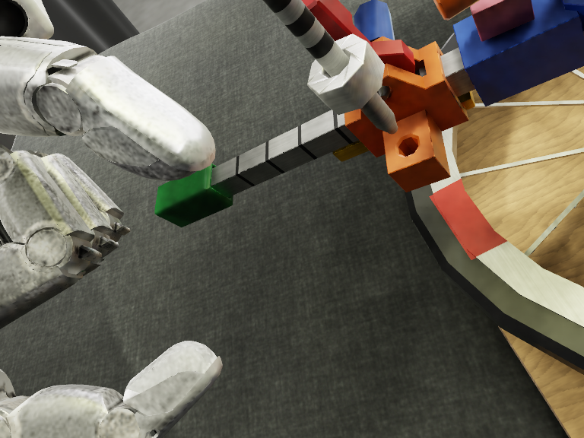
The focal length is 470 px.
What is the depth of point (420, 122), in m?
0.191
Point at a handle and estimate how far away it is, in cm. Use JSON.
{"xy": [178, 200], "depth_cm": 25.7}
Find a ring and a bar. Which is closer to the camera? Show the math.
Ring: at (350, 80), depth: about 14.4 cm
Bar: at (242, 177), depth: about 24.3 cm
Comparison: 14.4 < 24.3
Closer: ring
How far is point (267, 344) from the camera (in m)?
0.315
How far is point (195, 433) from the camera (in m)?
0.306
